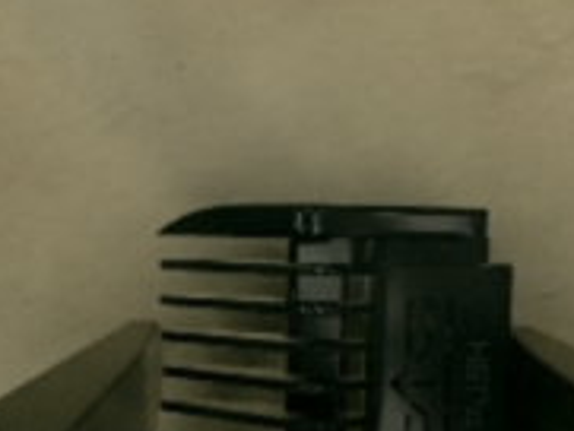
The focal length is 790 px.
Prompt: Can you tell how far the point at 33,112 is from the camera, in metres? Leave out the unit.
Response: 0.134

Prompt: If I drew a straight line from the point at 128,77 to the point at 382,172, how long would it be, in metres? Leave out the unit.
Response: 0.045

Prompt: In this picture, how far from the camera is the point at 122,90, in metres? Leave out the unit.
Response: 0.134

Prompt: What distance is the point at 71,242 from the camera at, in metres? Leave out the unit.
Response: 0.133

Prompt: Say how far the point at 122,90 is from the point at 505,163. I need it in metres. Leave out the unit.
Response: 0.066

